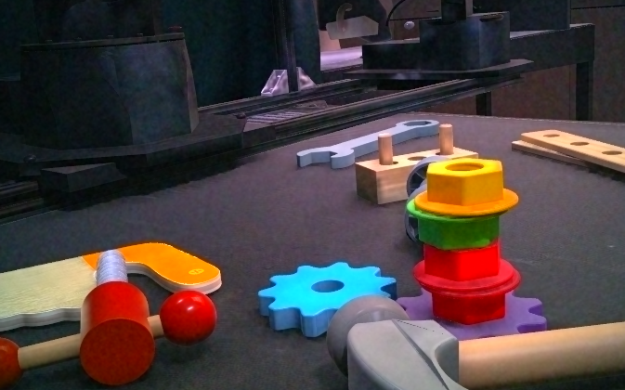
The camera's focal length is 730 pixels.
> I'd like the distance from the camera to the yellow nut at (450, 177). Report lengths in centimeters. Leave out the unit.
23.1
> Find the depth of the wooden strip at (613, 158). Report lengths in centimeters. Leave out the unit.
44.8
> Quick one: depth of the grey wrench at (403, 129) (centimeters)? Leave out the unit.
61.6
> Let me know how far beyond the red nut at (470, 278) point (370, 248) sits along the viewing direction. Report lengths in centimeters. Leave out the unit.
11.6
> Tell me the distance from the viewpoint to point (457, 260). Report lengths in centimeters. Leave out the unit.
23.7
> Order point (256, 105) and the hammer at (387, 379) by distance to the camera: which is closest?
hammer at (387, 379)
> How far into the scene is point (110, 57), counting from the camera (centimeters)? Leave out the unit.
50.9
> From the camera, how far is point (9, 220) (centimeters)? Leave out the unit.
47.2
